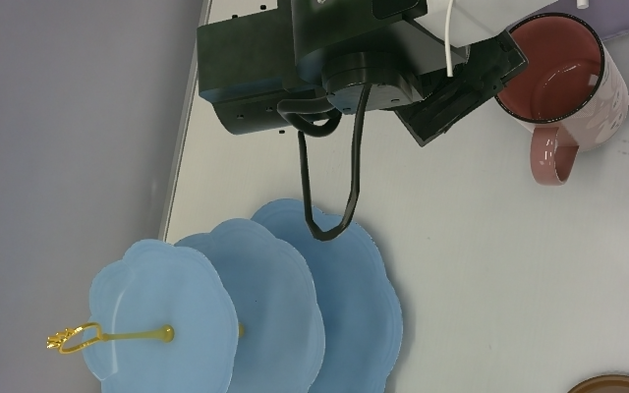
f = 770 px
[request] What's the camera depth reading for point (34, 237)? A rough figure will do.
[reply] 79 centimeters or so.
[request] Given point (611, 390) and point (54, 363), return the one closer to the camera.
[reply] Looks like point (611, 390).
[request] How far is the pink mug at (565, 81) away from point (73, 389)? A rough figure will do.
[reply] Around 61 centimeters.
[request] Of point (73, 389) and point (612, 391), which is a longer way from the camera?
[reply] Point (73, 389), by depth.
